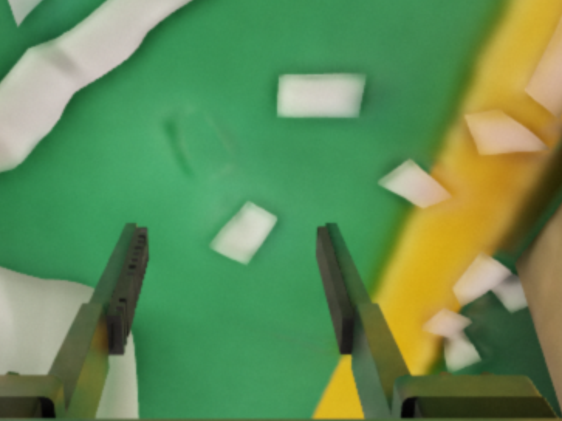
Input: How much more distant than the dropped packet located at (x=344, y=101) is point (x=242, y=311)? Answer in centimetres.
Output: About 8.0 cm
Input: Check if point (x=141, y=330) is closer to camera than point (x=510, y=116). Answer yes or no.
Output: No
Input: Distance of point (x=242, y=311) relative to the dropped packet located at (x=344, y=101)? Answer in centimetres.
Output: About 14.2 cm
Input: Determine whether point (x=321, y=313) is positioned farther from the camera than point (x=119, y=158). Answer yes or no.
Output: Yes
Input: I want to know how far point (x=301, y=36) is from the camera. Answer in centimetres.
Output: About 27.2 cm
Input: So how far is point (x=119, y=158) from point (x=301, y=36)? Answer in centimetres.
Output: About 10.3 cm
